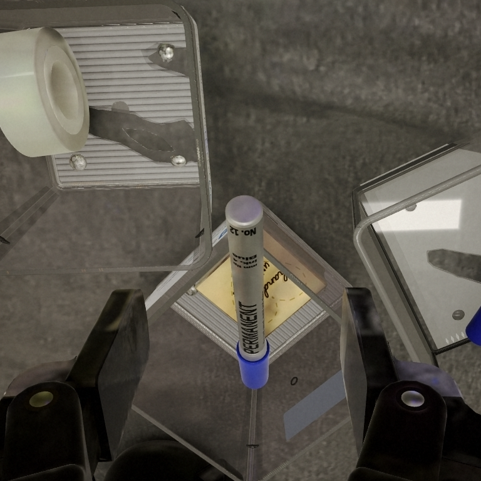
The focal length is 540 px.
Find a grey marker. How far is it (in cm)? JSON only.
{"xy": [250, 281], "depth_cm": 21.0}
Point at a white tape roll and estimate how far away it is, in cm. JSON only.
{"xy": [51, 123], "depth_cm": 21.8}
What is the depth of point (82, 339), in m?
0.328
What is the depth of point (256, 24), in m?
0.253
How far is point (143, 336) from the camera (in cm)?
14.0
